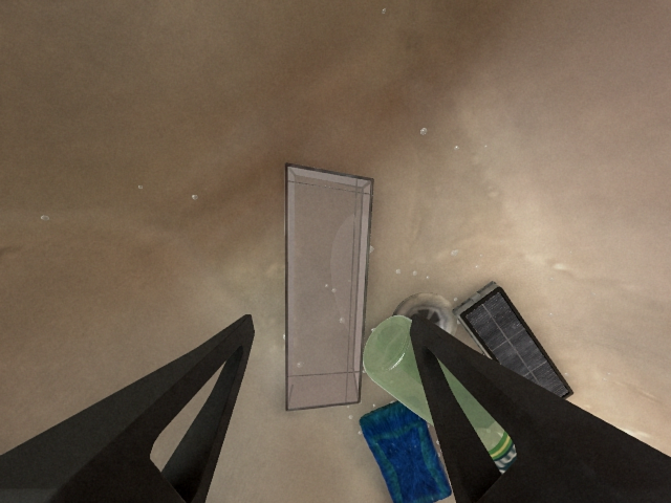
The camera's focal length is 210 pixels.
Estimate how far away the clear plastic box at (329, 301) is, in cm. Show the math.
Physical size ≈ 18.8 cm
Edges: (329, 169), (329, 407)
Size in pixels = 407 - 169 = 238 px
Depth = focal length · physical size / size in pixels = 210 · 18.8 / 238 = 16.6 cm
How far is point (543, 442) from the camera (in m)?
0.045
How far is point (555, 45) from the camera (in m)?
0.106
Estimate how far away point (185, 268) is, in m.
0.170
